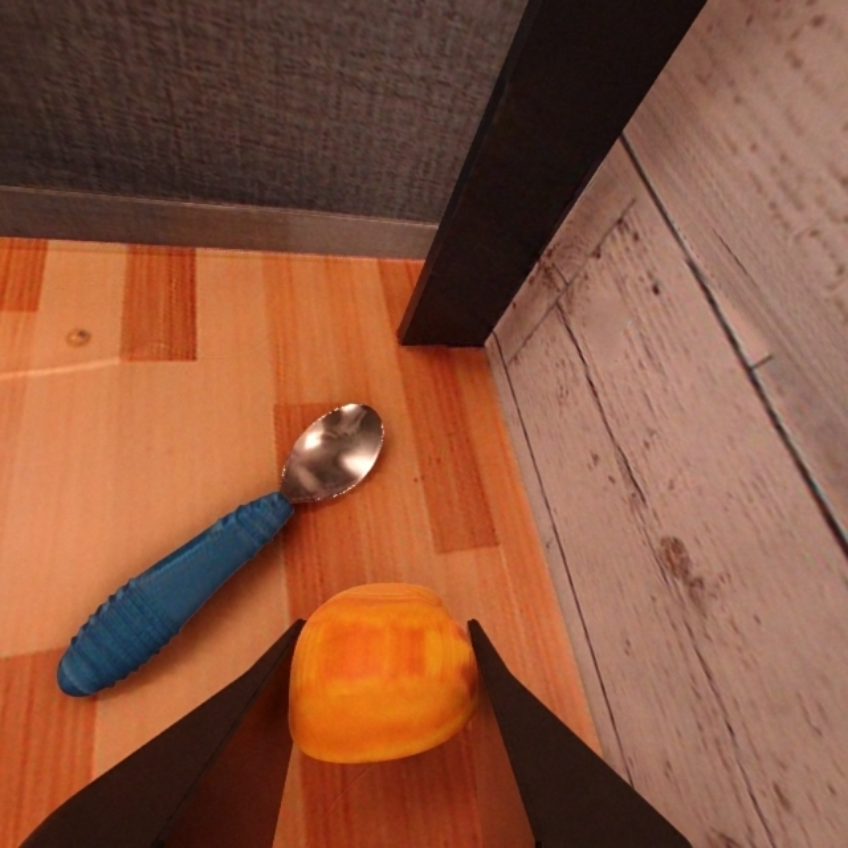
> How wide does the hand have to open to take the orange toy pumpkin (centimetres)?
Approximately 4.3 centimetres
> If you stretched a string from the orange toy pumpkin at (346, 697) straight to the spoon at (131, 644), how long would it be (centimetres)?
Approximately 9.3 centimetres
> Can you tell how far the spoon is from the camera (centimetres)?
Approximately 15.1 centimetres
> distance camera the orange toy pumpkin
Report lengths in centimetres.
Approximately 9.8 centimetres
